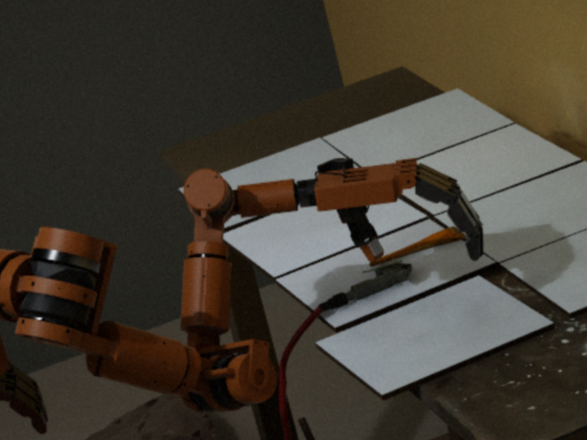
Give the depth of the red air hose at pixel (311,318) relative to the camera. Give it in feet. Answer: Approx. 13.3ft
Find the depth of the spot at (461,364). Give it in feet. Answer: Approx. 12.4ft
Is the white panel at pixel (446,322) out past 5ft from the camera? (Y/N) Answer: Y
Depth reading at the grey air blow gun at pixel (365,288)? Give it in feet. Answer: Approx. 13.3ft
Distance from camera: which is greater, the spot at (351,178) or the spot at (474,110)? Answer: The spot at (474,110)
